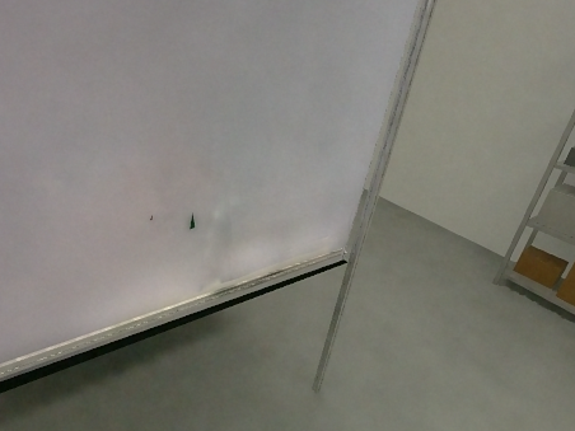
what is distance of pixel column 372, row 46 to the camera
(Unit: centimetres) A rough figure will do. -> 101 centimetres
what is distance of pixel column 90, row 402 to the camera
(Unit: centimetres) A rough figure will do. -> 149 centimetres
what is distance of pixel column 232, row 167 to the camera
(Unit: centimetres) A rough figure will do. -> 90 centimetres
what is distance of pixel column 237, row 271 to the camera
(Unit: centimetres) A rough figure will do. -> 108 centimetres
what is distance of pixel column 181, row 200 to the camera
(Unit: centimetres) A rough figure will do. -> 85 centimetres
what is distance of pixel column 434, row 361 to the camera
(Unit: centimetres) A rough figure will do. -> 203 centimetres
